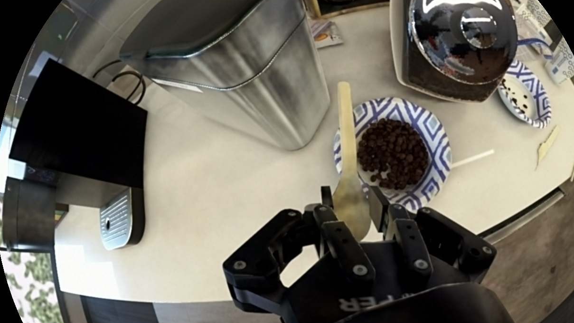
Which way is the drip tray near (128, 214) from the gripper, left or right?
Left

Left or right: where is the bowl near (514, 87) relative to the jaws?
Right

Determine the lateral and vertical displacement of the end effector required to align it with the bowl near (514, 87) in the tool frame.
Right: 36.7 cm; up: 17.1 cm

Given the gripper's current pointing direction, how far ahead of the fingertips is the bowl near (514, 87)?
13.7 cm

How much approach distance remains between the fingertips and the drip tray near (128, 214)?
12.7 cm

